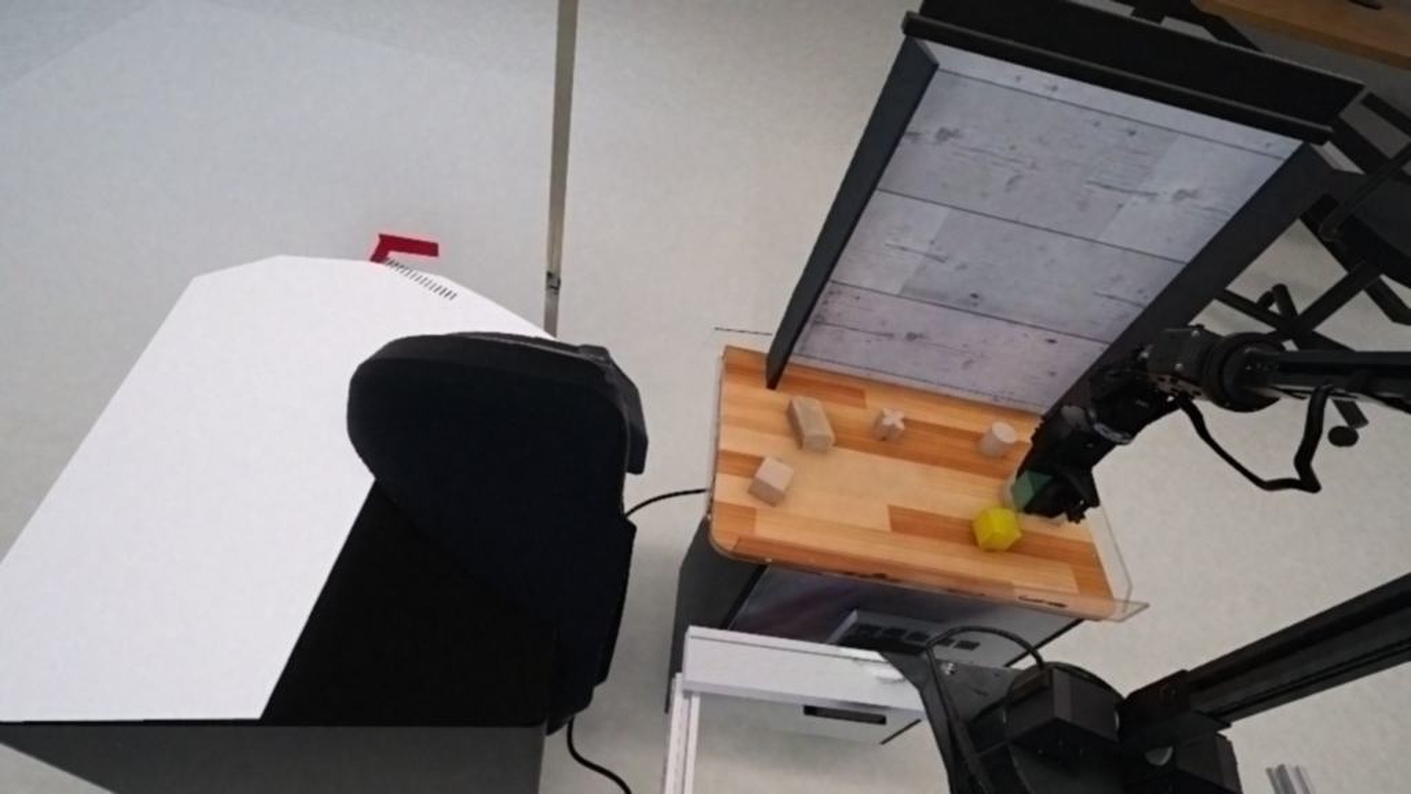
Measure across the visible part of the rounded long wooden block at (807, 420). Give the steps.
True size ≈ 6.1 cm
Edge pixels: (798, 395), (819, 452)
Apparent size = √((819 − 798)² + (452 − 395)²) = 61 px
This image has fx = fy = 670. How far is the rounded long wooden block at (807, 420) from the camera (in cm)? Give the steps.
Distance from the camera = focal length × true size / apparent size = 670 × 6.1 / 61 = 67.0 cm
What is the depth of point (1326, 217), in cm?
162.8
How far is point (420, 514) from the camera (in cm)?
58.2
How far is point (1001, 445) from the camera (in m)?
0.707
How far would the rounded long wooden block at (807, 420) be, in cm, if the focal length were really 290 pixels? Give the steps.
Distance from the camera = focal length × true size / apparent size = 290 × 6.1 / 61 = 29.0 cm
